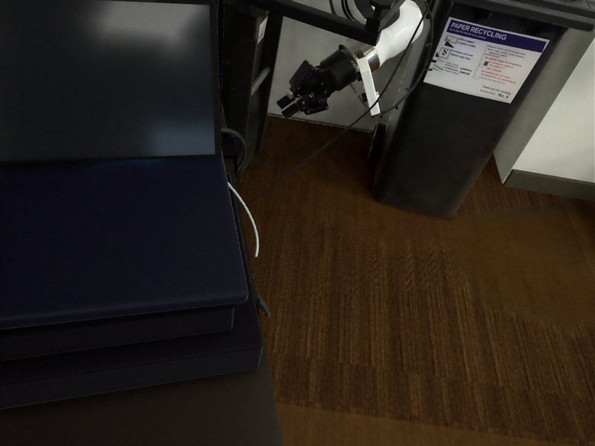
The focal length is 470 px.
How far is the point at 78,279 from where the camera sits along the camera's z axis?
592 mm

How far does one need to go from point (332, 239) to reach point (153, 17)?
137.3 cm

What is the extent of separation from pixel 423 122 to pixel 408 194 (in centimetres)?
37.2

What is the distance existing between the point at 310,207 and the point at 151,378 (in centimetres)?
144.1

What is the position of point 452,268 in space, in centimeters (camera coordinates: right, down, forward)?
(63.4, 18.7, 193.3)

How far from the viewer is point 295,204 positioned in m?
2.05

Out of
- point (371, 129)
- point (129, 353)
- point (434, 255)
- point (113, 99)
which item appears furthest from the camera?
point (371, 129)

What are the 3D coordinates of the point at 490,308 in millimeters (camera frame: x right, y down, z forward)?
(746, 330, 1826)

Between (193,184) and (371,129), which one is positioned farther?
(371,129)

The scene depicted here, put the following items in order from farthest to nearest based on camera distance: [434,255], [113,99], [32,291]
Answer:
[434,255]
[113,99]
[32,291]

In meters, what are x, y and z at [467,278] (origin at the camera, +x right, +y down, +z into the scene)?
(0.688, 0.225, 1.909)

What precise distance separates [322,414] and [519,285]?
100.3 cm

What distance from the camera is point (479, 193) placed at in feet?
7.44

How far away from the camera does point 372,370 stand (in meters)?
1.59

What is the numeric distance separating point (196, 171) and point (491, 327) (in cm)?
143.1

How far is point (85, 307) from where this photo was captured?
568 millimetres

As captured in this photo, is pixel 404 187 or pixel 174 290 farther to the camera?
pixel 404 187

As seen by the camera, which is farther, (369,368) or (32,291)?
(369,368)

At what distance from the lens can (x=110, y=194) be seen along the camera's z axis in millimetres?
691

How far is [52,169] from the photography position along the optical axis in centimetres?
70.8

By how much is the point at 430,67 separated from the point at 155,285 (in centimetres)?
133.8

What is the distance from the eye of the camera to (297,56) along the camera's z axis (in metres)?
2.21

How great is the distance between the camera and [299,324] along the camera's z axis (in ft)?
5.47
